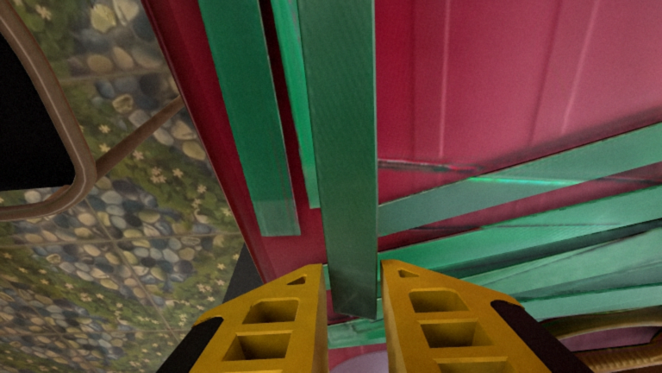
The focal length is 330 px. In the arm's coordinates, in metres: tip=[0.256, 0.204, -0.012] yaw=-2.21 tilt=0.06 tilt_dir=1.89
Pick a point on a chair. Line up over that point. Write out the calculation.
Chair: pixel (27, 144)
Spot straight below the gripper: (350, 200)
Error right in the image: about -0.330 m
Error up in the image: about -0.050 m (measured parallel to the ground, though from here the point appears above the landing spot)
Image right, in the arm's axes = (cos(yaw), sin(yaw)) = (cos(-2.21), sin(-2.21)) = (-0.597, -0.803)
Image up, in the arm's axes = (-sin(yaw), cos(yaw)) = (0.803, -0.597)
Move = error right * image right + error up * image up = -0.330 * (-0.597, -0.803) + (-0.050) * (0.803, -0.597) = (0.157, 0.295) m
New position = tip + move = (0.256, 0.204) + (0.157, 0.295) = (0.413, 0.499) m
Distance to move = sqrt(0.157^2 + 0.295^2) = 0.334 m
Already lined up (within 0.02 m)? 0.334 >= 0.02, so no
